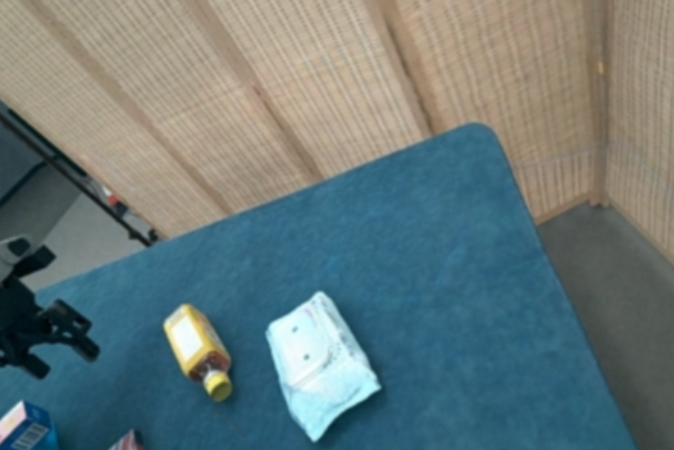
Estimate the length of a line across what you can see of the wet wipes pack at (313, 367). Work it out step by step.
Real size ≈ 10.8 cm
Edge pixels: (281, 387), (356, 341)
Apparent size = sqrt((356 - 281)^2 + (387 - 341)^2) = 88 px
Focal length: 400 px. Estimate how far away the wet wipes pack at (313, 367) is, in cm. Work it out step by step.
Distance from the camera = focal length * real size / apparent size = 400 * 10.8 / 88 = 49.1 cm
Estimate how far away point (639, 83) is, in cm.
100.3
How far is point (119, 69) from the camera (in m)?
1.320
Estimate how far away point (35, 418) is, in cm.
63.4
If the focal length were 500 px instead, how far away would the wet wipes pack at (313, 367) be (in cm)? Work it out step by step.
Distance from the camera = focal length * real size / apparent size = 500 * 10.8 / 88 = 61.4 cm
